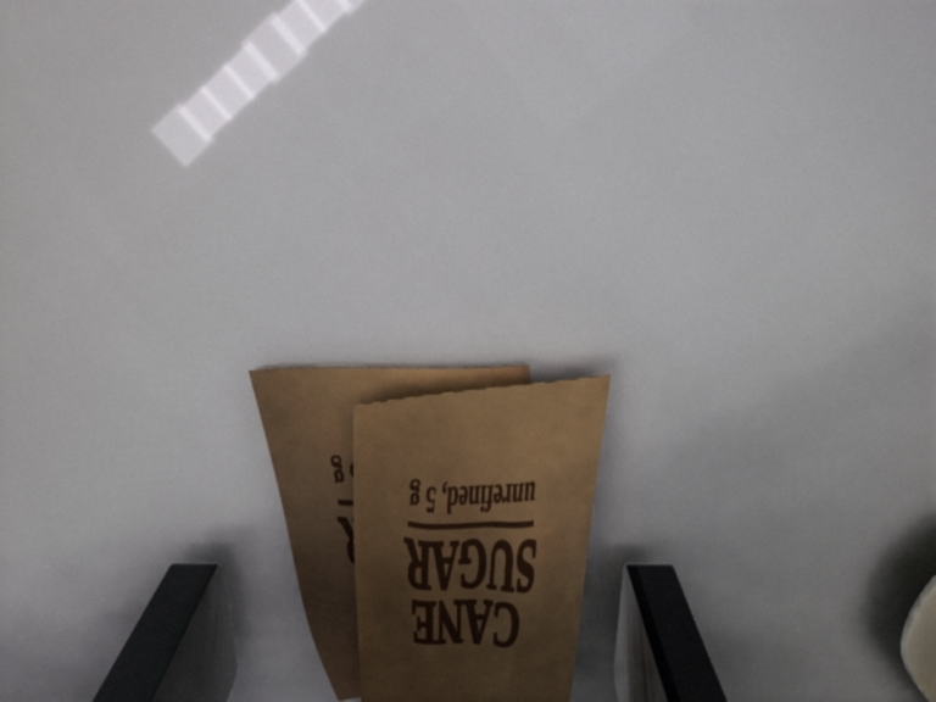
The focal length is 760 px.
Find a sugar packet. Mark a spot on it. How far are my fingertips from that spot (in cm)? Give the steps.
Where the fingertips would meet: at (427, 594), depth: about 11.6 cm
Sugar packet: at (492, 569), depth: about 10.6 cm
Ahead = object depth - fingertip depth = 10.6 - 11.6 = -1.0 cm
Right of the fingertips: about 1.0 cm
Down from the fingertips: about -0.7 cm
Straight-line distance = sqrt(ahead^2 + right^2 + down^2) = sqrt((-1.0)^2 + 1.0^2 + (-0.7)^2) = 1.6 cm
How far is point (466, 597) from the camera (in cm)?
10.9
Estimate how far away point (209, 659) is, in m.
0.102
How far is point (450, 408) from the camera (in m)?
0.099
